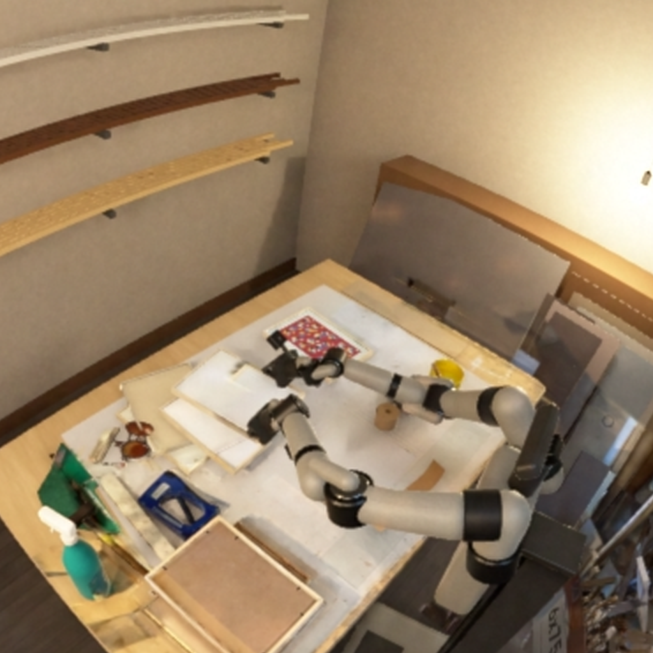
Prompt: need distance the surface at (503, 170) to the teal spray bottle at (83, 569)
1: 37ft
2: 8ft
3: 17ft
4: 79ft
Response: 2: 8ft

Prompt: Answer this for the image: the surface at (503, 170) closer to the camera than the teal spray bottle at (83, 569)?
1: Yes
2: No
Response: 2: No

Prompt: Compared with the surface at (551, 186), is the surface at (180, 299) closer to the camera?
1: Yes
2: No
Response: 2: No

Prompt: how far away is the surface at (457, 163) from the camera in this shot
1: 9ft
2: 4ft
Response: 1: 9ft

Prompt: what depth is the surface at (11, 345) at
1: 8ft
2: 2ft
3: 4ft
Response: 1: 8ft

Prompt: Is the surface at (48, 503) further back in the scene than the surface at (546, 152)?
1: No
2: Yes
Response: 1: No

